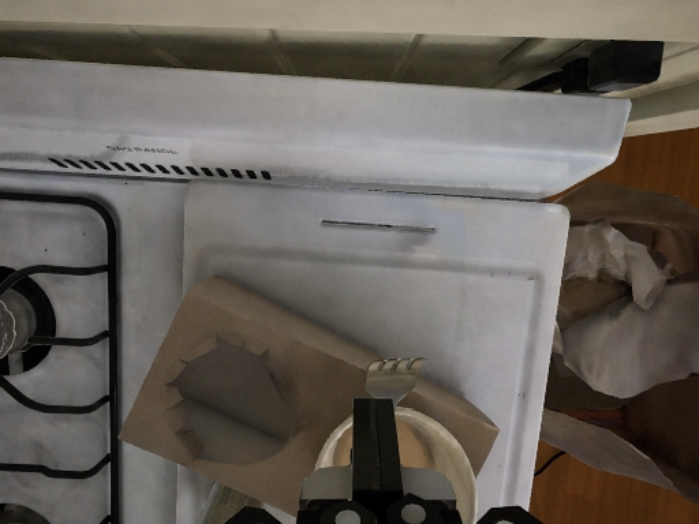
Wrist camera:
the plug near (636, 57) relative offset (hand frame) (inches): 5.3 right, 4.2 up, 5.4 forward
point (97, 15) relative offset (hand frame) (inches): 4.2 left, 4.7 up, 3.7 forward
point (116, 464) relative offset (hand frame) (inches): 8.4 left, 8.9 down, 8.4 forward
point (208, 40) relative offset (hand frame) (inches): 3.6 left, 4.6 up, 8.0 forward
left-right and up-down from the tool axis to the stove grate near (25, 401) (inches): 10.5 left, 5.9 down
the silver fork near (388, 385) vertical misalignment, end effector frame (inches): 2.1 down
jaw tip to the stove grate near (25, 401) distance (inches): 14.4
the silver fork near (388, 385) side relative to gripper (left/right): right
